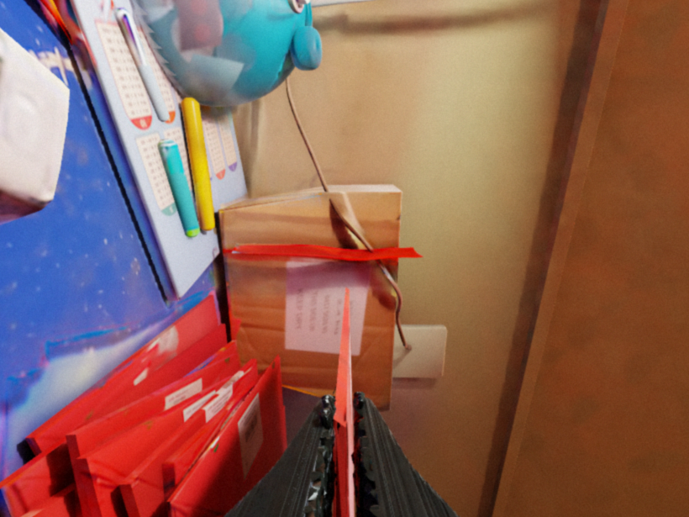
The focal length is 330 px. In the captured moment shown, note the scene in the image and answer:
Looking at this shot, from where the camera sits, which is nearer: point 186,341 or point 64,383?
point 64,383

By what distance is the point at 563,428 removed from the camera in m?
0.51

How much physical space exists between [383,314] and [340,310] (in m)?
0.04

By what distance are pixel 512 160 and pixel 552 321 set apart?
236mm

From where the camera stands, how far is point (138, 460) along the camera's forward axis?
6.93 inches

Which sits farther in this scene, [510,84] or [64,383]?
[510,84]

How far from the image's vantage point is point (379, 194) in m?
0.31

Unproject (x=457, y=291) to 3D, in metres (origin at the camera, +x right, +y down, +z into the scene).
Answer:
(0.160, 0.048, 0.449)

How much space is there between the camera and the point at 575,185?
383 mm

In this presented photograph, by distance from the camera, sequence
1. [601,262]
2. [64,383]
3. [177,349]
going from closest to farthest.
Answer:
[64,383] < [177,349] < [601,262]

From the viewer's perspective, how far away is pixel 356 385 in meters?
0.37

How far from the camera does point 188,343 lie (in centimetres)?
28.4

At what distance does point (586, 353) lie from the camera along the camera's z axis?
466 millimetres

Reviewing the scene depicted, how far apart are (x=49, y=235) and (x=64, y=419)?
93 mm

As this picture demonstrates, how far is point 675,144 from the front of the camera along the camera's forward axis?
1.224 feet

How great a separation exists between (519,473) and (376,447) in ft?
2.20

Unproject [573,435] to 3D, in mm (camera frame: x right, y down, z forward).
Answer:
(382, 296, 517)
